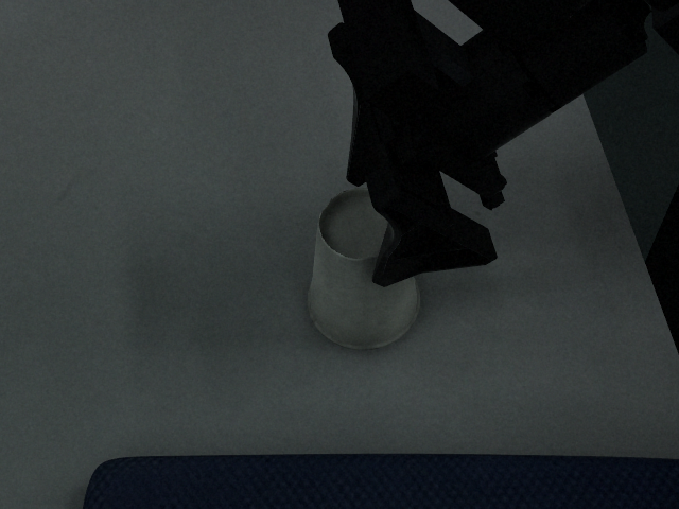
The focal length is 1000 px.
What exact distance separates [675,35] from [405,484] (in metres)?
0.28

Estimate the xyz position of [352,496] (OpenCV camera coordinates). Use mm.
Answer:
(8, 139, 569)

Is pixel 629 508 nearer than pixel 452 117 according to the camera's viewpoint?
No

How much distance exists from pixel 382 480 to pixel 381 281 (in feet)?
0.38

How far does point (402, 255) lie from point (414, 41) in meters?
0.15

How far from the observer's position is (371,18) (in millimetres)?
461

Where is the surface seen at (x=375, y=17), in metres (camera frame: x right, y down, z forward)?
(0.016, -0.109, 0.459)

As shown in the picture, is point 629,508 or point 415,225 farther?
point 629,508

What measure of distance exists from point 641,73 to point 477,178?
132.6cm

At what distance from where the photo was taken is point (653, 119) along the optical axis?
1.69m

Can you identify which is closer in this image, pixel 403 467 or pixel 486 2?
pixel 486 2

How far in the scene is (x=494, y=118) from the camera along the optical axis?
50.8 centimetres

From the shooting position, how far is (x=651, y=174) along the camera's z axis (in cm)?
163.0

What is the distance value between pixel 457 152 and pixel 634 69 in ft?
4.39

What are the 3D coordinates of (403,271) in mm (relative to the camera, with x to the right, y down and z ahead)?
(38, 10, 590)

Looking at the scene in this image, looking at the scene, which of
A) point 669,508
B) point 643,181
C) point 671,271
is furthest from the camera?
point 643,181

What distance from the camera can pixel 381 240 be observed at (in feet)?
2.00

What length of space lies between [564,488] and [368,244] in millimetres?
183

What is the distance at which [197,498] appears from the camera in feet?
1.88

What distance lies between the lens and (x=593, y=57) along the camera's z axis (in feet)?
1.58

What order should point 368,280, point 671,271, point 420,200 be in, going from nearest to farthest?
point 420,200
point 368,280
point 671,271

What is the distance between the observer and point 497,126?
20.14 inches

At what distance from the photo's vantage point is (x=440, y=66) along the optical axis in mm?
491
